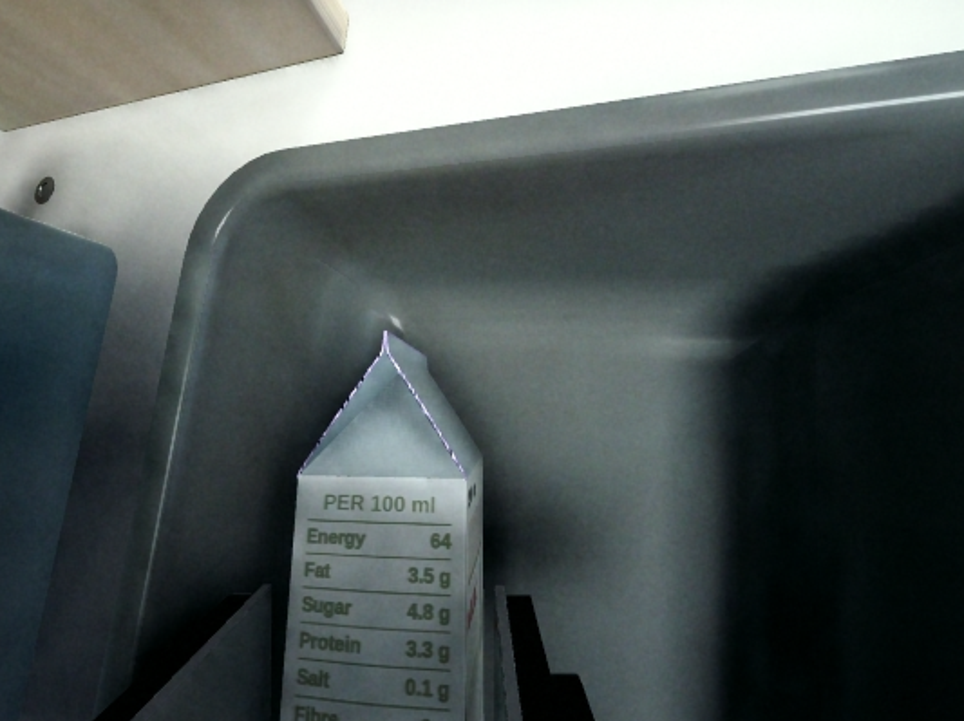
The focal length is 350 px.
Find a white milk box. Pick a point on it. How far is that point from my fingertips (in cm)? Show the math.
Where the fingertips would meet: pixel (385, 655), depth ~ 7.5 cm
White milk box: pixel (378, 559), depth ~ 7.1 cm
Forward = object depth - fingertip depth = 7.1 - 7.5 = -0.4 cm
Right of the fingertips ~ 0.0 cm
Down from the fingertips ~ -2.3 cm
Straight-line distance = sqrt(forward**2 + right**2 + down**2) = sqrt((-0.4)**2 + 0.0**2 + (-2.3)**2) = 2.3 cm
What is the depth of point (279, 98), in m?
0.074
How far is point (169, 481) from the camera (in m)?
0.065
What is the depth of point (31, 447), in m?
0.070
